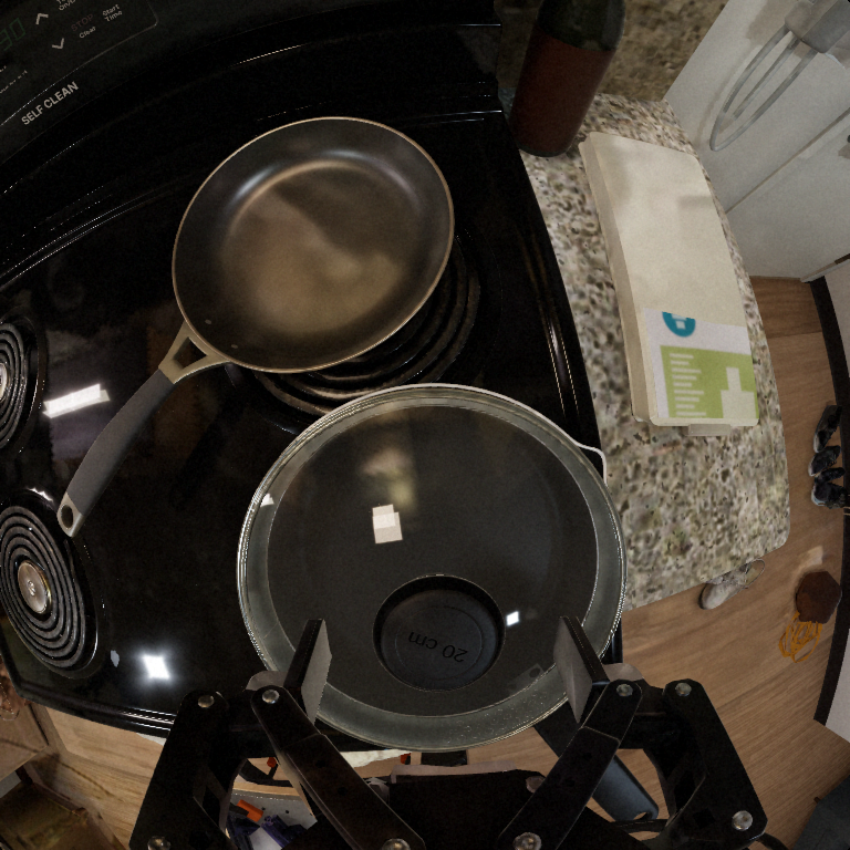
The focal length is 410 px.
Relative to my gripper, is the cream rectangular package at (671, 315) on the left or the right?
Right.
What is the stove burner coil at (433, 323)'s position relative to the fingertips, in the tool frame, in mm?
Left 1 mm, up 119 mm and forward 171 mm.
Which sits nearest the claw tips: the frying pan at (250, 265) or the dark bottle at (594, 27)?
The frying pan.
Specify the displacement of the fingertips to pixel (396, 4), resolved along the gripper's left-right, up-down and forward-back axes. Answer in mm.
Left 31 mm, up 414 mm and forward 159 mm.
Along the gripper's pointing direction, how far is the fingertip plane from the cream rectangular package at (671, 315), in mm?
178 mm.
how much to move the arm left or right and up or down so it lines up with pixel (186, 238)
Answer in mm.
Left 196 mm and up 197 mm.
Would the jaws have to travel up or down in the wrist-cam image to be aimed directly at the cream rectangular package at (671, 315)?
Up.
Along the approach direction, how far must the gripper still advance to reach pixel (186, 238), in mm?
159 mm.
